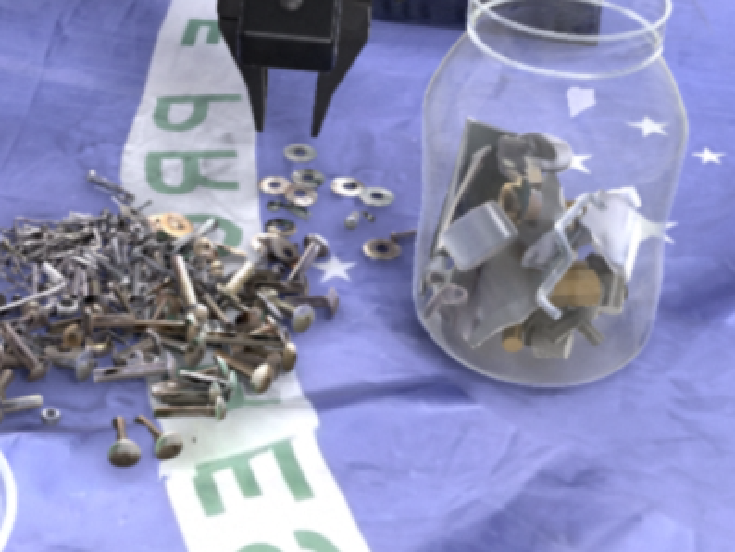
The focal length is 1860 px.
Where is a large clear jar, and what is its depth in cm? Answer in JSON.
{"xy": [519, 173], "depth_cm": 70.7}
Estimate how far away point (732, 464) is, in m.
0.721
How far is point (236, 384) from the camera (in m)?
0.745
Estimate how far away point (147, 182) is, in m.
0.904
